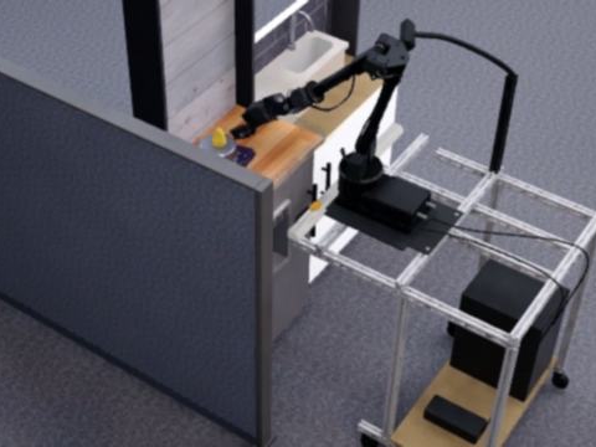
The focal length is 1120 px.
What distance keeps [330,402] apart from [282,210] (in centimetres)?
53.1

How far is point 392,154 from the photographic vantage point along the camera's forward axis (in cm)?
355.5

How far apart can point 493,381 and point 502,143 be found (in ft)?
2.01

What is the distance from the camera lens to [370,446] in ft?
8.87

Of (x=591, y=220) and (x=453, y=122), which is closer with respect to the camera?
(x=591, y=220)

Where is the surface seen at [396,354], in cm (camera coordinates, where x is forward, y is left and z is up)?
(244.2, -21.4, -28.4)

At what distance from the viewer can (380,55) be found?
2.18m

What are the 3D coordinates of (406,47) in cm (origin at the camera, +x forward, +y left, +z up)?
(229.9, -22.2, 35.8)

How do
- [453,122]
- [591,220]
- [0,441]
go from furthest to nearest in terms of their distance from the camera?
[453,122]
[0,441]
[591,220]

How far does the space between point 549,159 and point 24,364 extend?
173.2 cm

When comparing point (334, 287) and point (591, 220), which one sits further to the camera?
point (334, 287)

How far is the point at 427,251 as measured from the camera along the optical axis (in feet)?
7.77

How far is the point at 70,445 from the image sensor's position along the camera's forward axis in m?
2.71

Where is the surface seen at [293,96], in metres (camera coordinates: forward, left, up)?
(2.314, 0.009, 0.262)

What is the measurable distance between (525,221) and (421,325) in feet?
1.78

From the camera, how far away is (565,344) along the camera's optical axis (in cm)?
277.7

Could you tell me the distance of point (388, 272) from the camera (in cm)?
316.7

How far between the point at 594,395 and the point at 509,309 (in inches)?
17.48

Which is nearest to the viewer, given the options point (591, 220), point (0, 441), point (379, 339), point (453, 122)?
point (591, 220)

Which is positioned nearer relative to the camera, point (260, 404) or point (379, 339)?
point (260, 404)

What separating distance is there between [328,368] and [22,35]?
1857 mm

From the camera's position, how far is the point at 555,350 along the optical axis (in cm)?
296.8

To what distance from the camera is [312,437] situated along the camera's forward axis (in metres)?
2.74
